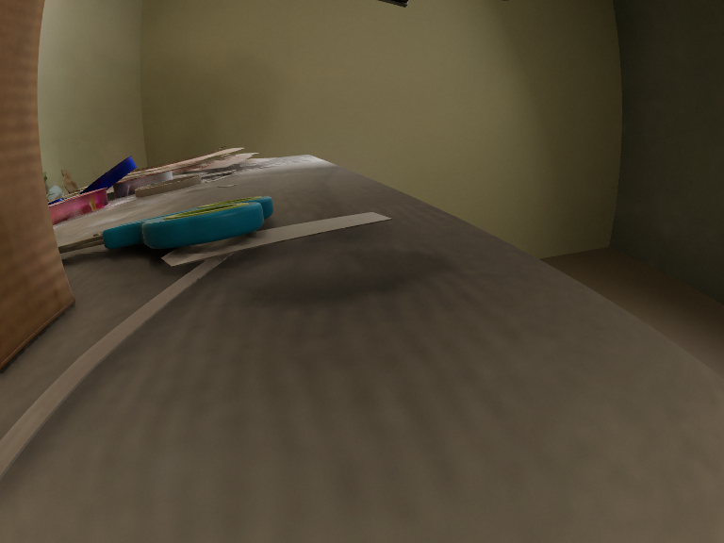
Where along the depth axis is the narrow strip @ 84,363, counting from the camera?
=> 3.5 cm
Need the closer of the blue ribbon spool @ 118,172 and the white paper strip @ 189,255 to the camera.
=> the white paper strip
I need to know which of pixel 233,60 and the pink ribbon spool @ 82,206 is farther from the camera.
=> pixel 233,60
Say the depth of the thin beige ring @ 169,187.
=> 27.7 cm
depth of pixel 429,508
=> 2.2 cm
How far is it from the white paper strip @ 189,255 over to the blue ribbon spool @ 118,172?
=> 36.0 cm
